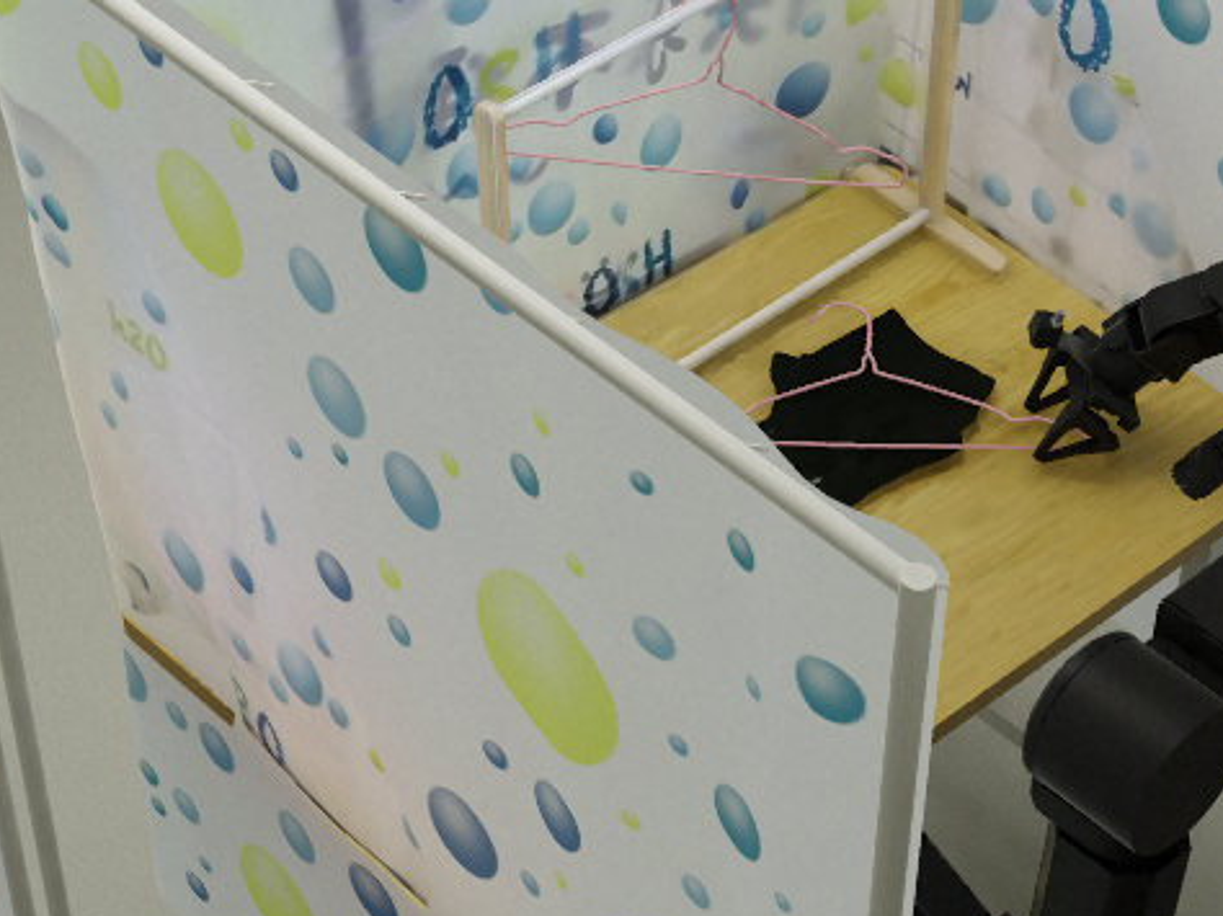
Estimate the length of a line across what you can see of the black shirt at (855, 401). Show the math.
Physical size: about 19.3 cm
Edge pixels: (774, 400), (972, 403)
Size in pixels = sqrt((972 - 774)^2 + (403 - 400)^2) = 198 px
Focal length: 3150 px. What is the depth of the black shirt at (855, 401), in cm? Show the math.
Distance from the camera = focal length * physical size / size in pixels = 3150 * 19.3 / 198 = 307.0 cm
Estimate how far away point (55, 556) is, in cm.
390.9
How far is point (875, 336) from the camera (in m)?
3.115
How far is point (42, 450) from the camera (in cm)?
404.5
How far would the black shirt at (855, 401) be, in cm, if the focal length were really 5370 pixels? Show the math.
Distance from the camera = focal length * physical size / size in pixels = 5370 * 19.3 / 198 = 523.4 cm
